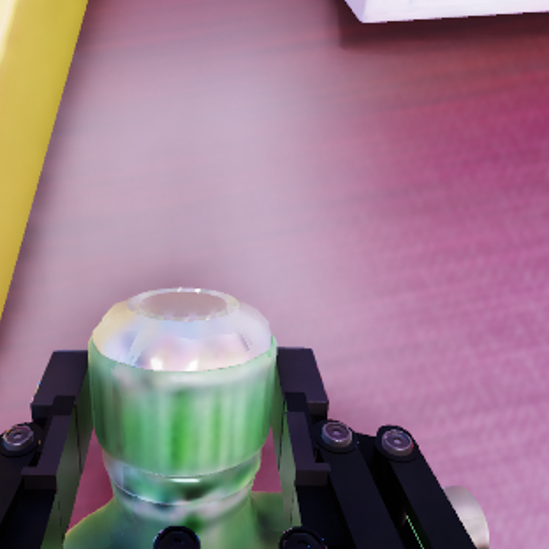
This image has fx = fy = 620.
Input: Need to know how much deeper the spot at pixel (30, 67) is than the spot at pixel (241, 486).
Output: The spot at pixel (30, 67) is farther by 4.0 cm.
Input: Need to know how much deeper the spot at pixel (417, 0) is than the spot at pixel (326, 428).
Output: The spot at pixel (417, 0) is farther by 9.6 cm.
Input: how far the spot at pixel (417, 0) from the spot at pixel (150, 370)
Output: The distance is about 15.9 cm.
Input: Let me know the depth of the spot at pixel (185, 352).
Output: Roughly 11.1 cm from the viewpoint.
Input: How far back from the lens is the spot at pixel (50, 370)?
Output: About 11.9 cm.
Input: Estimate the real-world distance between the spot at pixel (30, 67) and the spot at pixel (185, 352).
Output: That's roughly 10.5 cm.
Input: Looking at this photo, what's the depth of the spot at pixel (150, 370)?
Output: I'd say 11.0 cm.
